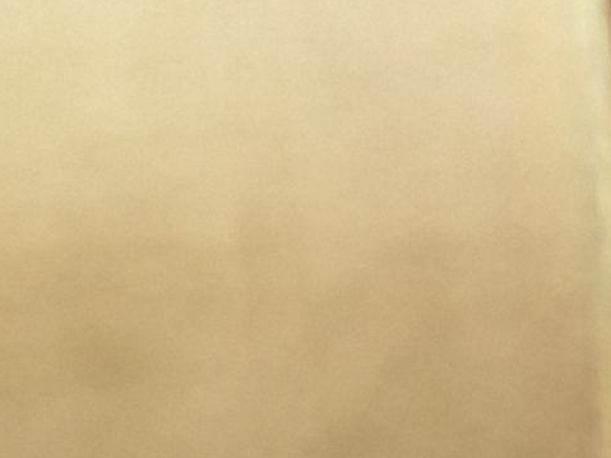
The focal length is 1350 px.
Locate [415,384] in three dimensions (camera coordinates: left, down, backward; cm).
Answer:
(-0.8, 1.1, -9.7)

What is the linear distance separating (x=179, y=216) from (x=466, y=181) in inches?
0.85

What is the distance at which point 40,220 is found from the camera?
0.100 metres

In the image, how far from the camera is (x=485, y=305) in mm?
98

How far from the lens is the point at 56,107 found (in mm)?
102

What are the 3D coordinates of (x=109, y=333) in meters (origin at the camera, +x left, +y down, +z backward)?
(0.014, 0.008, -0.098)

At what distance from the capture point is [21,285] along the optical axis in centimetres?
9.9

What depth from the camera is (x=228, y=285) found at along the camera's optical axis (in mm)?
99

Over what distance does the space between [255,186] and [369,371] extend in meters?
0.016

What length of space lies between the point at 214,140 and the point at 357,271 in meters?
0.015

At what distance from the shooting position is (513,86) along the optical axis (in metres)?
0.102

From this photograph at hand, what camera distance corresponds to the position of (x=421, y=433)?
96mm

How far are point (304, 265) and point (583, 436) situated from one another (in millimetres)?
23

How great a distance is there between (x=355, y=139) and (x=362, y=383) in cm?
1.8

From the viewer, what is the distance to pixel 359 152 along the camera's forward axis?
0.332 feet

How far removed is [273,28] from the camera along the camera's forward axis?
0.104m

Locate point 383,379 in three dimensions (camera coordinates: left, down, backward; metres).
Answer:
(-0.006, 0.011, -0.097)

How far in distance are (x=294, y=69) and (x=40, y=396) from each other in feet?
0.101
